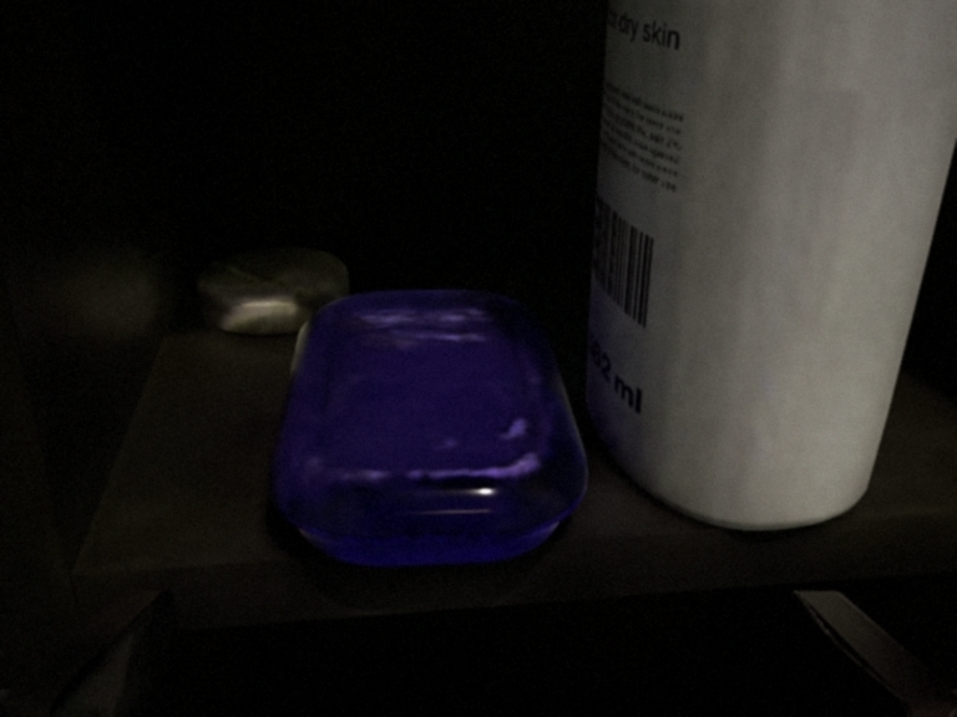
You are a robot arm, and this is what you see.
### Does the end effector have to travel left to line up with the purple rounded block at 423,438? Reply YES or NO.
YES.

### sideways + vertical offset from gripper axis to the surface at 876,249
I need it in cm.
In gripper coordinates, pointing the fingers straight at the surface at 876,249 calls for a shift of 7.5 cm to the right and 5.7 cm up.

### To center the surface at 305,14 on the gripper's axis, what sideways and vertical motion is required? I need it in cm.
That's 6.1 cm to the left and 14.5 cm up.

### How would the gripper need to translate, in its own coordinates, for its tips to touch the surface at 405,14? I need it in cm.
Move the gripper 2.6 cm to the left, 14.6 cm up and 20.9 cm forward.

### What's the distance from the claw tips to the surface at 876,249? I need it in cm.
That's about 10.4 cm.

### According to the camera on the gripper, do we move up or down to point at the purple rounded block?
In the picture, up.

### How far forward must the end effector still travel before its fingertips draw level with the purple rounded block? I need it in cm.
6.3 cm ahead.

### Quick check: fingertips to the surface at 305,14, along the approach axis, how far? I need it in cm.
Around 20.5 cm to go.

